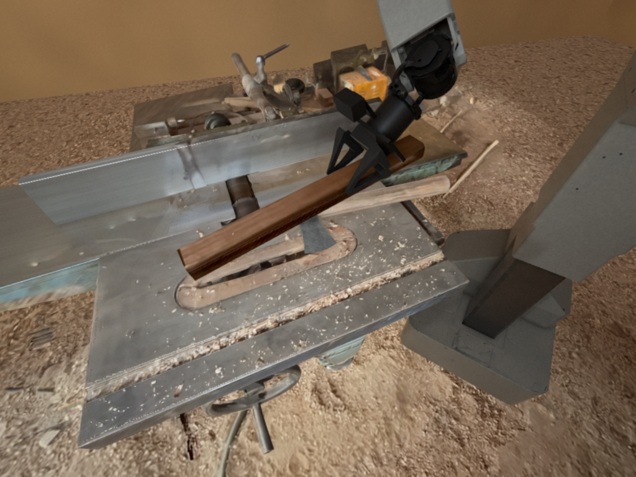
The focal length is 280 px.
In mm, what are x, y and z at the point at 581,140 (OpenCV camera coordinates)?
(575, -215, 615)

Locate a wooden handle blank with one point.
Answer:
(318, 193)

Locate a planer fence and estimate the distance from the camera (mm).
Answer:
(154, 164), 611 mm

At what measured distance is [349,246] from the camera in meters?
0.57

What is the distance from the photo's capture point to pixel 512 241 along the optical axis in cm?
102.5

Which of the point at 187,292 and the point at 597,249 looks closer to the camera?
the point at 187,292

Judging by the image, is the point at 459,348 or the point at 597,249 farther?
the point at 459,348

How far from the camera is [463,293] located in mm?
1216

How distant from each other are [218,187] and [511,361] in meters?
1.16

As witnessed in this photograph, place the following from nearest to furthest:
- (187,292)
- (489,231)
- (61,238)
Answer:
1. (187,292)
2. (61,238)
3. (489,231)

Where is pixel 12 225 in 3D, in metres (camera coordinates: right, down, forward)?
(-0.698, -0.029, 0.643)

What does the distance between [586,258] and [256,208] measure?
797mm

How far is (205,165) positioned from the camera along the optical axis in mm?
656

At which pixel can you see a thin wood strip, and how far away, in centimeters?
[466, 171], 211.2 centimeters

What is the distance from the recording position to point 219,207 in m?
0.66

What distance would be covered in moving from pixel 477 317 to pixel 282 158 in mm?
912

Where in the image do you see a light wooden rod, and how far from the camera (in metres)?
[367, 198], 0.616 metres

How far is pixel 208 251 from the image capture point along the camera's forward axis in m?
0.41

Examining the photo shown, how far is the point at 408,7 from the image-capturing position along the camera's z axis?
399mm

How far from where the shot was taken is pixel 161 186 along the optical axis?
2.144 ft

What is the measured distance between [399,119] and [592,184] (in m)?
0.46
